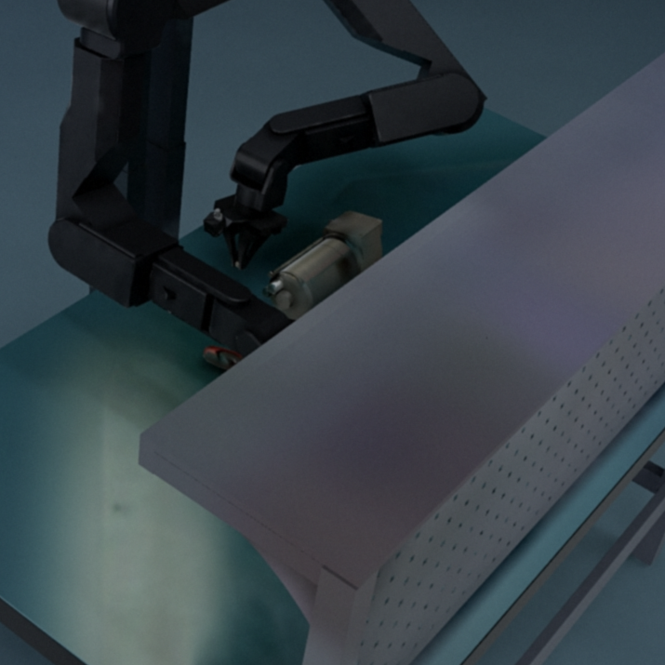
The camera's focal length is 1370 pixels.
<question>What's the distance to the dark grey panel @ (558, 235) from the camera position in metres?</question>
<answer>1.70</answer>
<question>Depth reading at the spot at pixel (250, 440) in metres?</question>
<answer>1.35</answer>
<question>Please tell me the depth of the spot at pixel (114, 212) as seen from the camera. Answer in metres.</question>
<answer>1.97</answer>
